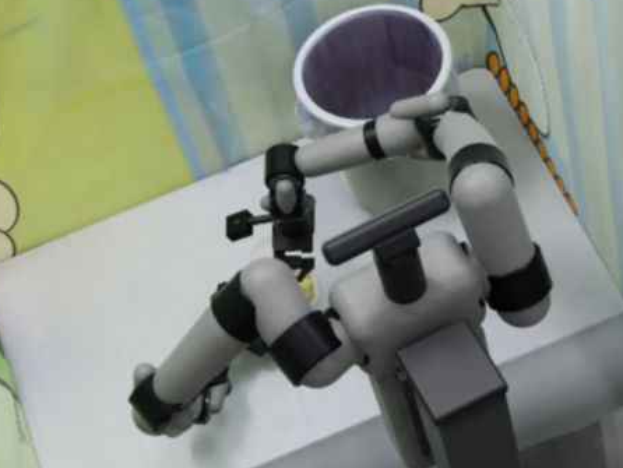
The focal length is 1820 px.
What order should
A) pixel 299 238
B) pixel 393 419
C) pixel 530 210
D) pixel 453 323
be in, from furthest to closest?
pixel 530 210 > pixel 299 238 > pixel 393 419 > pixel 453 323

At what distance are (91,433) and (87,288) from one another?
0.30m

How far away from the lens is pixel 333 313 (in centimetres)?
249.5

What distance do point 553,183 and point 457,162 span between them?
2.346 ft

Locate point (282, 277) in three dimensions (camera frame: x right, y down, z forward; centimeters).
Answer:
(-3.9, 5.9, 248.5)

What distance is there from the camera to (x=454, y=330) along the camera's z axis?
246.1 cm

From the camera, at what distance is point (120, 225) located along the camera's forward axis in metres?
3.30

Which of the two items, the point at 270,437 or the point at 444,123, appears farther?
the point at 270,437

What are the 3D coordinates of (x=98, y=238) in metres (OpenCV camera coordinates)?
(-0.386, 0.008, 3.297)

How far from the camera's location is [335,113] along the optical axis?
10.421ft

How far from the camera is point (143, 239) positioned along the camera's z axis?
3.27 m

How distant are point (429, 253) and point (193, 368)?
370mm

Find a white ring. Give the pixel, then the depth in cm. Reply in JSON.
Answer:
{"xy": [442, 77], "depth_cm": 295.5}

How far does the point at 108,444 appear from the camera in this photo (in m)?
3.04

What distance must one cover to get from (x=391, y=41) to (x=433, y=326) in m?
0.78

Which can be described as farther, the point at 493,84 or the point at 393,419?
the point at 493,84

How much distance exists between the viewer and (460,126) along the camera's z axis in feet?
8.53

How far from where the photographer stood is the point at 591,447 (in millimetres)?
3684
